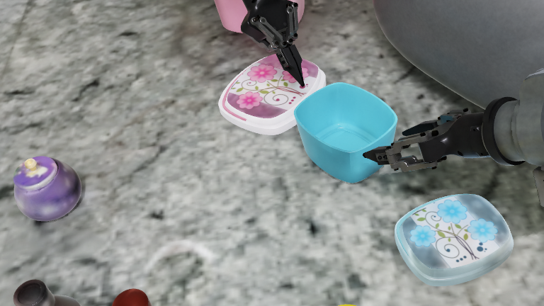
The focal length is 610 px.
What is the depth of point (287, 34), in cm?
88.7
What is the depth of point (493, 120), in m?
0.61
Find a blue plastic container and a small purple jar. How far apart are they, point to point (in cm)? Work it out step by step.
Blue plastic container: at (348, 129), depth ≈ 92.3 cm
Small purple jar: at (47, 200), depth ≈ 83.9 cm
Difference in the image plane ≈ 43.9 cm
Depth difference = 92.3 − 83.9 = 8.4 cm
Total distance = √(difference in the image plane² + depth difference²) = √(43.9² + 8.4²) = 44.7 cm
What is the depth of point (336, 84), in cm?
88.6
